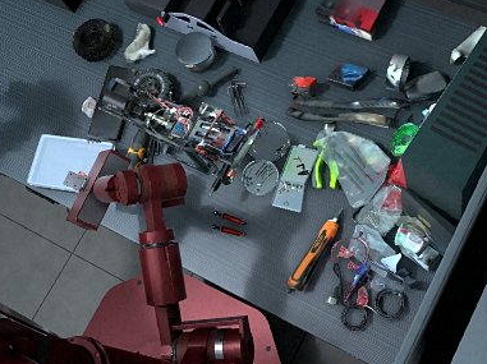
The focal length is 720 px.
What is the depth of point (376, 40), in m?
1.49
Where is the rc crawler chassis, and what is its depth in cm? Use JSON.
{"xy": [200, 130], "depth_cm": 131.4}
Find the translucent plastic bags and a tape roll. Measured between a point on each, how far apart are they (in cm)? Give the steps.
Translucent plastic bags: at (358, 173), depth: about 137.0 cm
Tape roll: at (398, 73), depth: about 138.2 cm
Offset in the image plane: about 20.8 cm
Depth offset = 138.2 - 137.0 = 1.2 cm
Total distance = sqrt(offset in the image plane^2 + depth offset^2) = sqrt(20.8^2 + 1.2^2) = 20.8 cm
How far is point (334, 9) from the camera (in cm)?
148.6
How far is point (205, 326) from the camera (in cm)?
114.1
